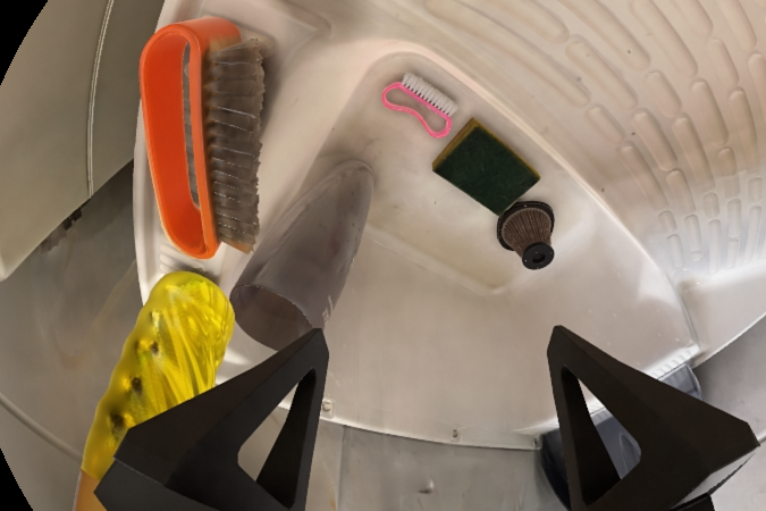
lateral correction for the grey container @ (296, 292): left
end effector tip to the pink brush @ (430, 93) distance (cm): 28.9
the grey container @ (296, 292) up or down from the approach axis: down
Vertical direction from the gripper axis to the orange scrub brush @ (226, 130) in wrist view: up
